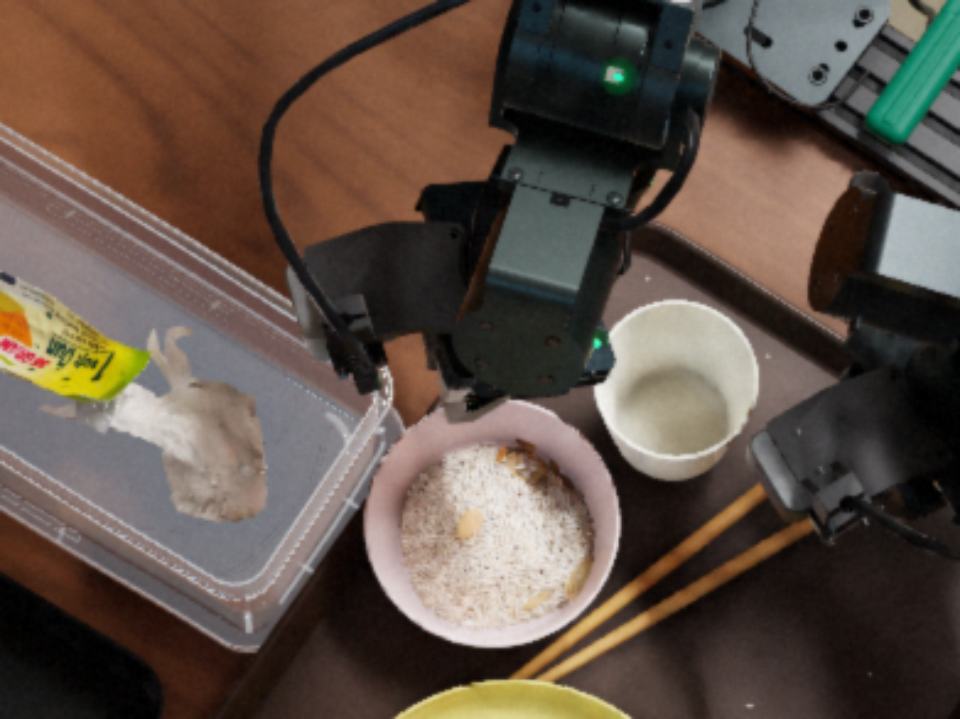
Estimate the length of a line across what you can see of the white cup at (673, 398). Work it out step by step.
True size ~ 8.6 cm
Opposite edges: (653, 475), (699, 304)
Size in pixels = sqrt((699 - 653)**2 + (475 - 304)**2) = 177 px
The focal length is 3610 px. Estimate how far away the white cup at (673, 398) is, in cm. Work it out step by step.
Distance = focal length * true size / size in pixels = 3610 * 8.6 / 177 = 175.4 cm
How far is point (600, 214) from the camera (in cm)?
145.1
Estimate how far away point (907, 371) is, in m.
1.624
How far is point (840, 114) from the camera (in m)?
1.763
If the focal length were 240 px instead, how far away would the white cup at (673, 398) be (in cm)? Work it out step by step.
Distance = focal length * true size / size in pixels = 240 * 8.6 / 177 = 11.7 cm
